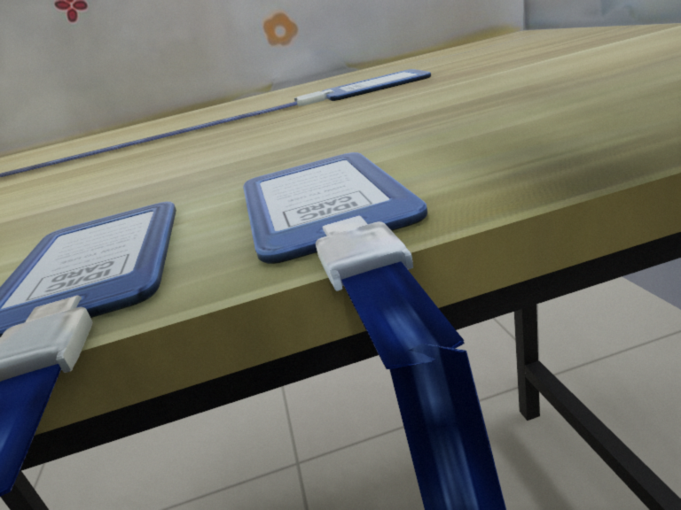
Hey, which is nearer the camera, the blue lanyard at 290,104 or the blue badge holder at 296,222?
The blue badge holder.

Hey, which is nearer the camera, the surface at 606,402 or the surface at 216,420?
The surface at 606,402.

Hey, which is nearer the camera, the surface at 589,443 or the surface at 302,430?
The surface at 589,443.

The surface at 680,378 and the blue badge holder at 296,222: distance?
113.6 centimetres.

